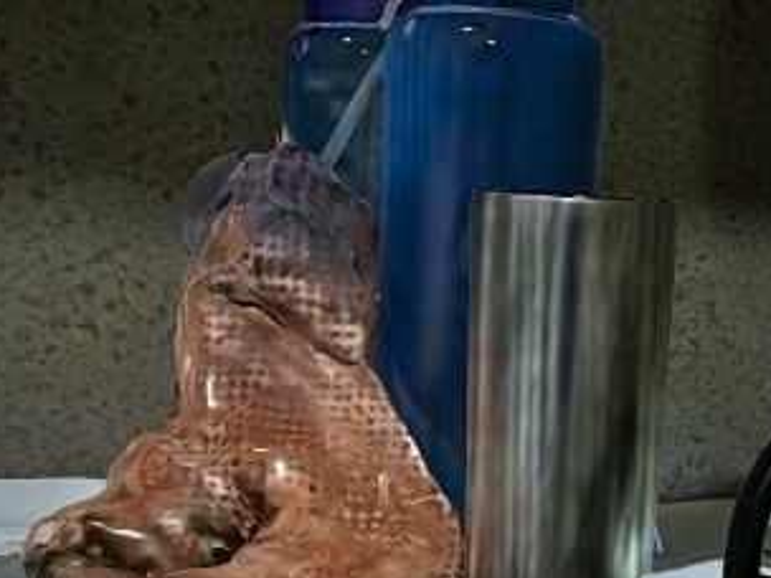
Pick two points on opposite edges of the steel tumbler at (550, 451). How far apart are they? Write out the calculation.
True span ≈ 7.0 cm
Opposite edges: (466, 448), (658, 457)
Apparent span = √((658 - 466)² + (457 - 448)²) = 192 px
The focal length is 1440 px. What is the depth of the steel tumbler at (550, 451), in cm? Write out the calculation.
Distance from the camera = focal length × true span / apparent span = 1440 × 7.0 / 192 = 52.5 cm
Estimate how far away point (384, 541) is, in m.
0.54
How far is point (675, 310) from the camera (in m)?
0.86
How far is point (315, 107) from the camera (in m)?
0.68
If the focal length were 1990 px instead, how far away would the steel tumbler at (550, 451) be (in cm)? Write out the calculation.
Distance from the camera = focal length × true span / apparent span = 1990 × 7.0 / 192 = 72.6 cm
